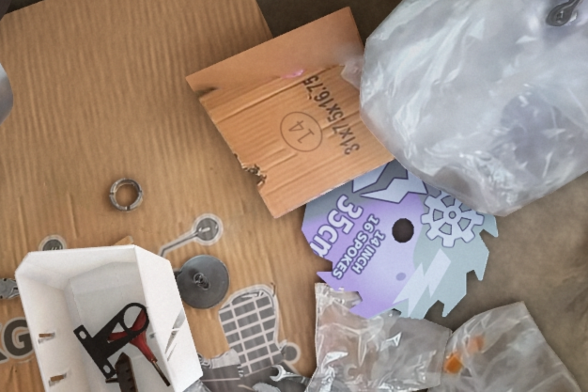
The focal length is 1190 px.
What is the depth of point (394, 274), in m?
1.292
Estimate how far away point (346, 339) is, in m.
1.272
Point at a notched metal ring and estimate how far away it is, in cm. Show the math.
Location: (118, 182)
Edge pixels: (114, 183), (138, 206)
Size in pixels = sqrt((138 - 114)**2 + (206 - 183)**2) = 33 px
Physical size ~ 3.9 cm
Depth = focal length * physical size / size in pixels = 1190 * 3.9 / 33 = 140.6 cm
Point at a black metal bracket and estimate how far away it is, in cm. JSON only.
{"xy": [95, 345], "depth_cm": 129.1}
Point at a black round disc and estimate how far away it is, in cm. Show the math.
Location: (200, 274)
Edge pixels: (203, 254), (203, 310)
Size in pixels = 310 - 254 = 56 px
Physical size ~ 6.1 cm
Depth = focal length * physical size / size in pixels = 1190 * 6.1 / 56 = 129.6 cm
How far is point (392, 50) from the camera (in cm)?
128.4
